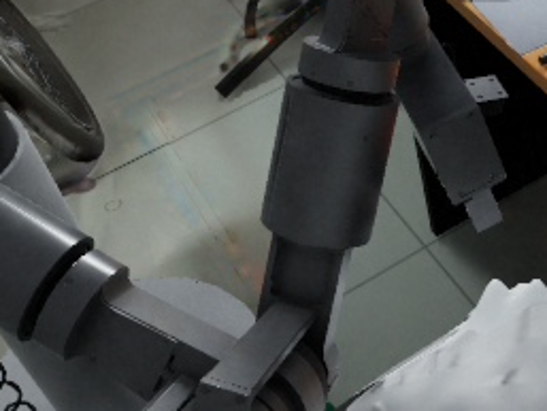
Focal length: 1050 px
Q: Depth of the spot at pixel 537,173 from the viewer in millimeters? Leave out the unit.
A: 2194
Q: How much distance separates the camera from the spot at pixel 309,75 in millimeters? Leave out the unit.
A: 626
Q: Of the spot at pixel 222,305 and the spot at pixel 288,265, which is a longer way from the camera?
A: spot at pixel 222,305
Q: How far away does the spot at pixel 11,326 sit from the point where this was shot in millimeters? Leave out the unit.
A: 658
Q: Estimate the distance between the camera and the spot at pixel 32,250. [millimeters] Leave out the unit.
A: 651
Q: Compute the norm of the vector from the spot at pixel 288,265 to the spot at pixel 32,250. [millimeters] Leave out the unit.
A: 154
